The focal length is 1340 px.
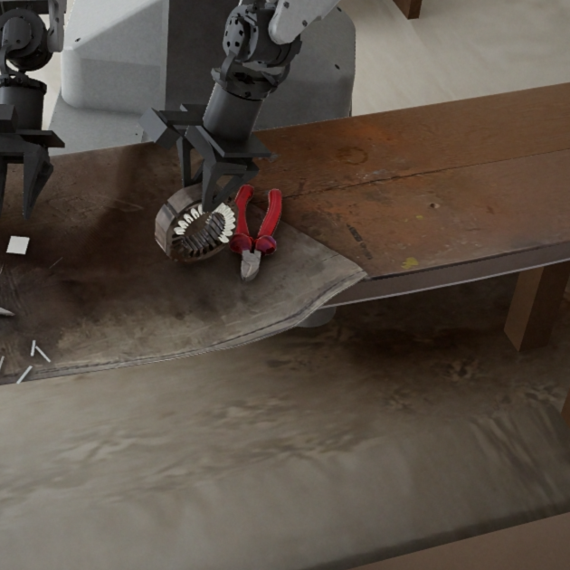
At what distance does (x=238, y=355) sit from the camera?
2186 mm

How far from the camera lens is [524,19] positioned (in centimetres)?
306.1

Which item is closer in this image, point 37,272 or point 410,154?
point 37,272

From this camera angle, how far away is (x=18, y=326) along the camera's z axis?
60.12 inches

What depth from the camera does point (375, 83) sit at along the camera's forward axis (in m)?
2.810

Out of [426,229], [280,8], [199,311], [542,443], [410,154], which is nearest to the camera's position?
[280,8]

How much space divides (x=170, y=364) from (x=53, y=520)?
35.5 centimetres

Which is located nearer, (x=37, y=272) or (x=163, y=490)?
(x=37, y=272)

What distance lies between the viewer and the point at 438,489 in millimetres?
2018

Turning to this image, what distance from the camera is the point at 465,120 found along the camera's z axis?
191.5 centimetres

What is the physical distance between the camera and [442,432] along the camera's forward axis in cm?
210.2

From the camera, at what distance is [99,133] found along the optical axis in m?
2.191

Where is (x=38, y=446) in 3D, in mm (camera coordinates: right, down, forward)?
(-369, 242, 2007)

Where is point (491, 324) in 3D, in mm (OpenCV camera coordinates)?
(354, 67, 2297)

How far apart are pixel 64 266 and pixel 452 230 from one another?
0.498 metres

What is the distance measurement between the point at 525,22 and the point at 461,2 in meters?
0.154

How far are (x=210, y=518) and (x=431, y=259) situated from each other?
0.535 metres
